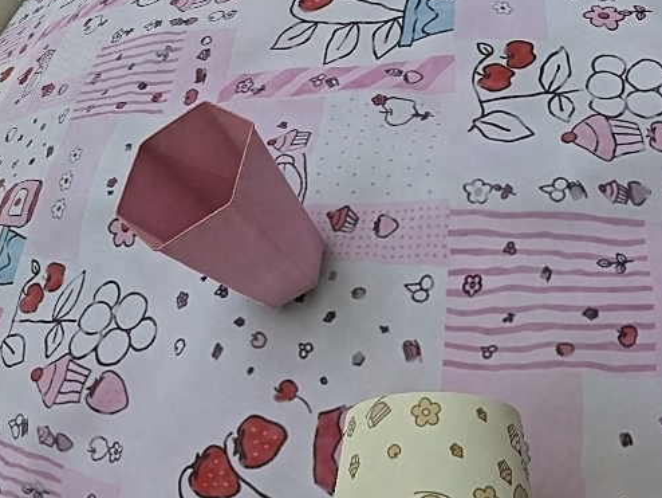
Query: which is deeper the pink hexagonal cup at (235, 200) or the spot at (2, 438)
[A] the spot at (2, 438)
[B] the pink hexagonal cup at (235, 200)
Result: [A]
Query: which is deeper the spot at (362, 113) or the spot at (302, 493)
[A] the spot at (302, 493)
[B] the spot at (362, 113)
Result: [B]
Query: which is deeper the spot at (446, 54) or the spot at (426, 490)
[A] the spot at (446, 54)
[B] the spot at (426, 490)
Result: [A]
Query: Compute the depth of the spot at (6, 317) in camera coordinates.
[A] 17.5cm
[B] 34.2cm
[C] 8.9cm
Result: [B]
